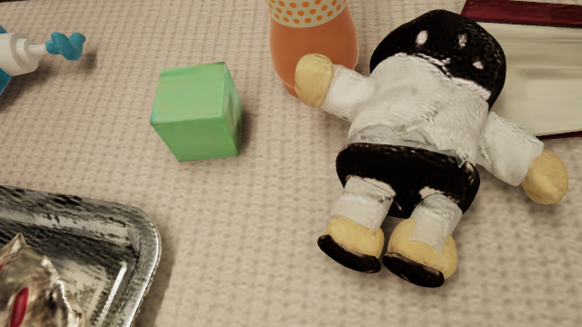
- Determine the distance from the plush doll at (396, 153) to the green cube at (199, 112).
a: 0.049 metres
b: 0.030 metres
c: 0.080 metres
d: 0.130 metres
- d
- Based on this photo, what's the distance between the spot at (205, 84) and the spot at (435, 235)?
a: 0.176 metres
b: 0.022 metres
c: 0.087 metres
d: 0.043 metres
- a
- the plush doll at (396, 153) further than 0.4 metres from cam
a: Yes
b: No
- b
